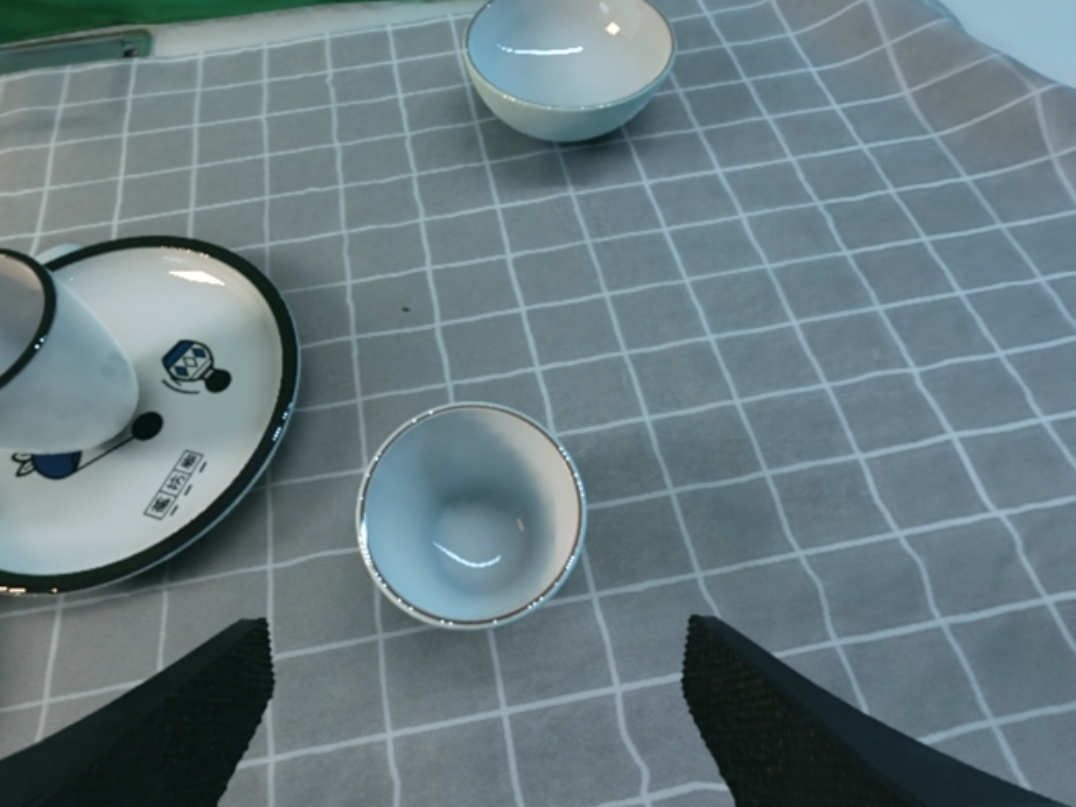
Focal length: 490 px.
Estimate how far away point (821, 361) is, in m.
0.256
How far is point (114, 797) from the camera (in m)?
0.071
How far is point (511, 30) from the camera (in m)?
0.326
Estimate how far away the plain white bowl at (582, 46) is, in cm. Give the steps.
Actual size: about 12.7 cm
Edges: (476, 88), (670, 23)
Size in pixels = sqrt((670 - 476)^2 + (88 - 23)^2) = 205 px
Depth = focal length * actual size / size in pixels = 490 * 12.7 / 205 = 30.4 cm
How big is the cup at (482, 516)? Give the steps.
Actual size: about 7.3 cm
Edges: (355, 516), (586, 516)
Size in pixels = 586 - 355 = 231 px
